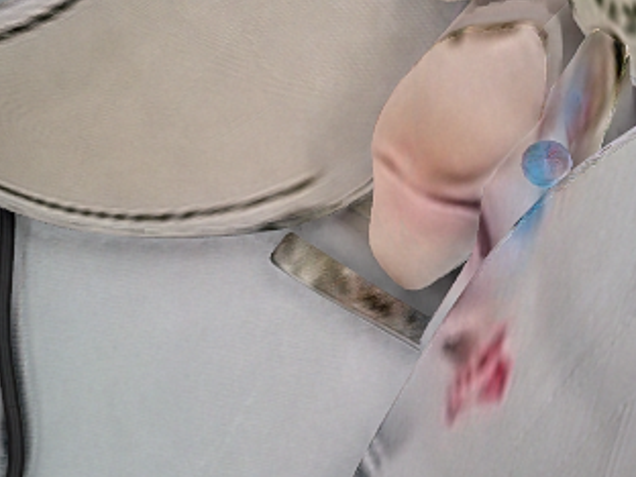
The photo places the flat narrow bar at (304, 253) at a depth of 143 cm.
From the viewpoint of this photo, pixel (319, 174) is 144 cm away.
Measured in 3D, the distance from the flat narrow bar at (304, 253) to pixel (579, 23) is 13 cm.
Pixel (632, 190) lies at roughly 136 cm from the camera.
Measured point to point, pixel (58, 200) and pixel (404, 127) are 13 cm apart.
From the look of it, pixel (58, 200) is 144 cm from the camera.
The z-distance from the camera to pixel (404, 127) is 140 cm.
